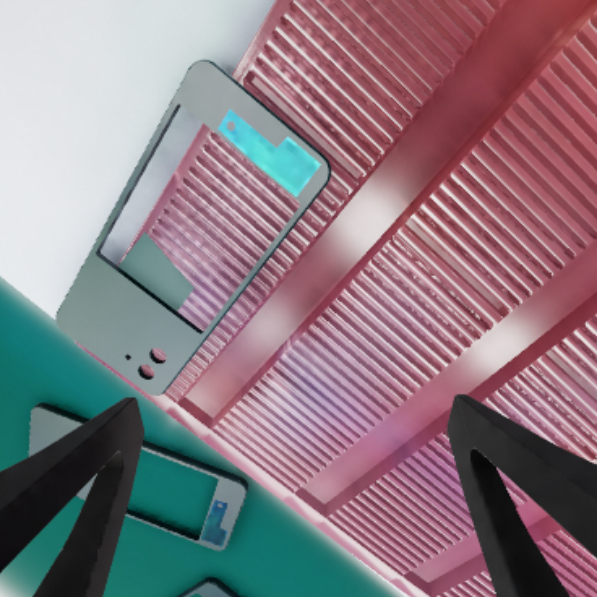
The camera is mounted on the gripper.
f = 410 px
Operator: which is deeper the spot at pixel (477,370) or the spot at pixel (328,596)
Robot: Looks like the spot at pixel (328,596).
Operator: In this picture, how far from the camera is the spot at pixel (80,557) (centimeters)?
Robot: Maybe 8.7 cm.
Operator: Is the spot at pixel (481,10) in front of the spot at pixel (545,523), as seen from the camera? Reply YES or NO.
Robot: YES.
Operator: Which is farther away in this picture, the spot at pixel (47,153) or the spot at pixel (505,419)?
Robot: It's the spot at pixel (47,153).
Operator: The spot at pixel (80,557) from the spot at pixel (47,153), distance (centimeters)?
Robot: About 20.0 cm apart.
